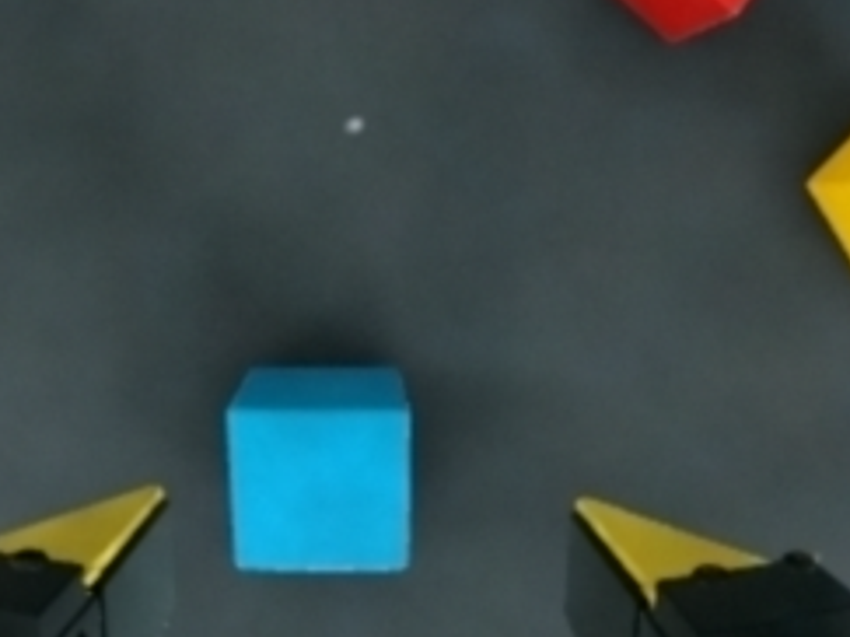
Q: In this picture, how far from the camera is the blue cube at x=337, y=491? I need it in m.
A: 0.13 meters
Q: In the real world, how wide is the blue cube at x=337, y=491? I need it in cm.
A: 3 centimeters
